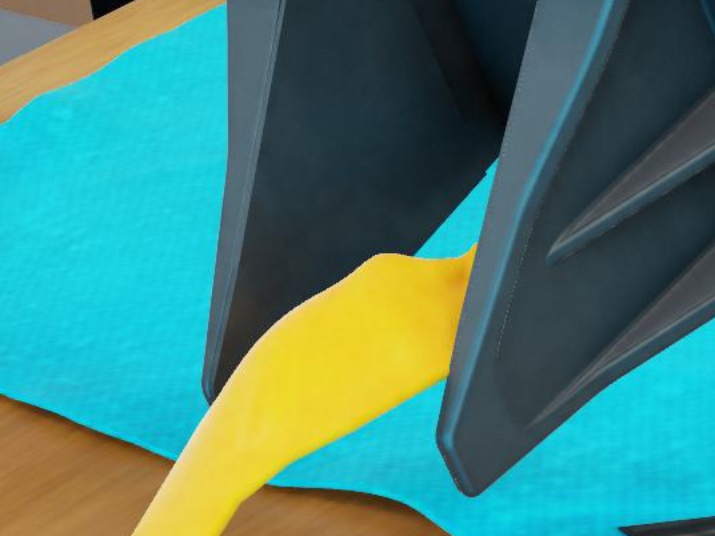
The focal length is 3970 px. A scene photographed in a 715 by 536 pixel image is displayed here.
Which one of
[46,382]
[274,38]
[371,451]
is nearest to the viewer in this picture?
[274,38]

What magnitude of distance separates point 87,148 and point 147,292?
8.0 cm

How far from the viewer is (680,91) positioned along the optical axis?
60.0 centimetres

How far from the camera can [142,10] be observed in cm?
94.1

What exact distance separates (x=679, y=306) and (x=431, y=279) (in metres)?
0.038

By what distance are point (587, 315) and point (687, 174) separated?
26 millimetres

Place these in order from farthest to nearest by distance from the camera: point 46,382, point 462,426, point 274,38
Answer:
point 46,382, point 274,38, point 462,426

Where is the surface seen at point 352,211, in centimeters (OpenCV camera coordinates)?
(-0.1, -0.9, 63.6)

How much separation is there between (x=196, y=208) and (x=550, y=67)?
0.255 meters

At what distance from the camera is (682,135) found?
59.8 centimetres

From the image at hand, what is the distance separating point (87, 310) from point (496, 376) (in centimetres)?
21.7

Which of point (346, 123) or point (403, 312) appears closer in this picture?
point (403, 312)

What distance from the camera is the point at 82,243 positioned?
0.818m

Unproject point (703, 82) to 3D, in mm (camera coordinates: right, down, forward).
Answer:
(53, -28, 603)

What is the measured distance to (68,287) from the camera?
2.622 ft

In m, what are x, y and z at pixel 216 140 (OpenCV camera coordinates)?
(-0.030, -0.027, 0.857)

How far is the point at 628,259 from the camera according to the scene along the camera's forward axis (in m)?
0.599

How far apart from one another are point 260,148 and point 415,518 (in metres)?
0.102

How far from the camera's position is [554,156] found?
57.8 centimetres

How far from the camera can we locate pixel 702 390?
0.718 meters

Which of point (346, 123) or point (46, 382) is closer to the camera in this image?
point (346, 123)

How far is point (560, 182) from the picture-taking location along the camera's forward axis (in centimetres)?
58.6

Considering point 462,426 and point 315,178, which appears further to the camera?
point 315,178
